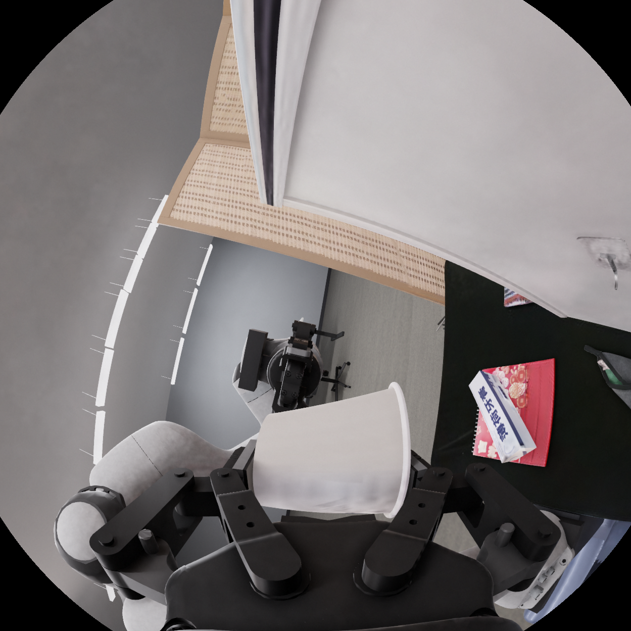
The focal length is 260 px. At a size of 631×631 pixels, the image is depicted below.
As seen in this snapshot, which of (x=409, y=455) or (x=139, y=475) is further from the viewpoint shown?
(x=139, y=475)

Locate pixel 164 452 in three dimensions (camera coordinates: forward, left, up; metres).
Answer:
(0.274, 0.203, -0.184)

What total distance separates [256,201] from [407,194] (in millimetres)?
753

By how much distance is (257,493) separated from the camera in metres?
0.103

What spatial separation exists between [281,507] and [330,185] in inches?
7.91

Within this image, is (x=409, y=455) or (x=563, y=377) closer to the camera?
(x=409, y=455)

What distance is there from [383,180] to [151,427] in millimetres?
401

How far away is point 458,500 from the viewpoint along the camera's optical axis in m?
0.077

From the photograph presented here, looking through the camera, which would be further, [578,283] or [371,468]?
[578,283]

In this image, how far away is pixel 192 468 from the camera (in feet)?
0.962

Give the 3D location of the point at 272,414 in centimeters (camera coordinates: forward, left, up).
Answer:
(13.4, 2.4, -5.4)

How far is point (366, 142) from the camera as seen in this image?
0.324 feet

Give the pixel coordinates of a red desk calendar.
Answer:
(533, 393)

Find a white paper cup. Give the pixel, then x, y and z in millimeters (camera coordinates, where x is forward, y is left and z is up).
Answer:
(356,470), at (100, -18, -69)

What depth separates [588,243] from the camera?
86 millimetres

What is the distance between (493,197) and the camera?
104mm

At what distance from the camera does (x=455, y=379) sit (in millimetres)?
640

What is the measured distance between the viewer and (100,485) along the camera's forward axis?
0.198 m

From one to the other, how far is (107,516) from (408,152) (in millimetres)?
370
